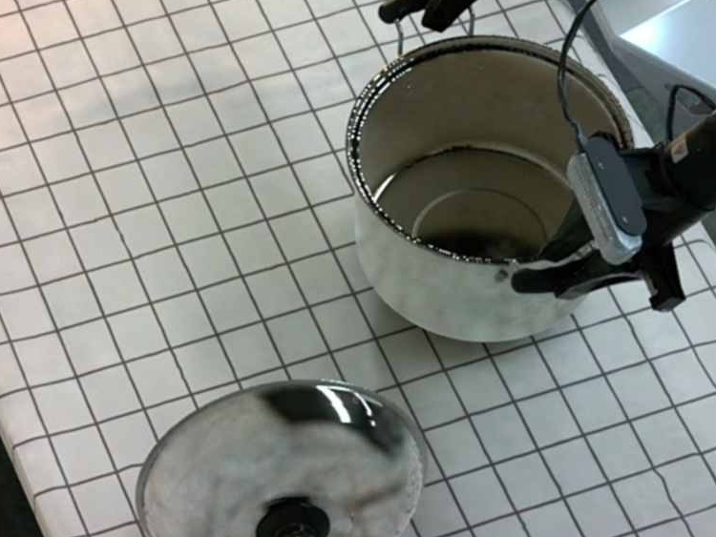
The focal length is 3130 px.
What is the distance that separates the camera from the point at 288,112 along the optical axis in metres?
2.637

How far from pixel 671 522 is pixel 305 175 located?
43.6cm

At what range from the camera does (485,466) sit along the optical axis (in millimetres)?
2434

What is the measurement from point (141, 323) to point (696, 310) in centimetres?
44.8

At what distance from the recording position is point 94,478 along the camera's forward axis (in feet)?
7.908

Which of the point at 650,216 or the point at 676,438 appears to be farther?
the point at 676,438

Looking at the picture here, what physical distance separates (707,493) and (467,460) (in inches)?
7.40

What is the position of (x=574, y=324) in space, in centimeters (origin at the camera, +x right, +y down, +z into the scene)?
(17.4, 4.5, 252.0)

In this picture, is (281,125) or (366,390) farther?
(281,125)

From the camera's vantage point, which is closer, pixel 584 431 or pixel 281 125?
pixel 584 431

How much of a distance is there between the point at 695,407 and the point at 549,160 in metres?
0.246

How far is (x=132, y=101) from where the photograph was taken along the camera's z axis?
263.7 cm

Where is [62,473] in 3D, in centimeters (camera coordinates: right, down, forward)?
(-22.7, 15.8, 240.9)

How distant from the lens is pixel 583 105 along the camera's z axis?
2.491 meters

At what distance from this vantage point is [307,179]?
8.515 ft

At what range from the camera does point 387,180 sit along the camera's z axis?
2561 mm

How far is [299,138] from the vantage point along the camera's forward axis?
2.621 meters

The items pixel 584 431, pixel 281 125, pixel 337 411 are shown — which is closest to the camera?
pixel 337 411

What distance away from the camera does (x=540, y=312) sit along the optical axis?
2.447 m

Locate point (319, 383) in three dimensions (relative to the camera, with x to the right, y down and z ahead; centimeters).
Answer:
(-2.7, 8.2, 221.9)

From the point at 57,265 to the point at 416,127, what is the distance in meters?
0.312

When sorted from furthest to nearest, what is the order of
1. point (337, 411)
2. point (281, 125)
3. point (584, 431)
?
point (281, 125) > point (584, 431) > point (337, 411)

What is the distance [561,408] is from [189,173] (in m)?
0.376
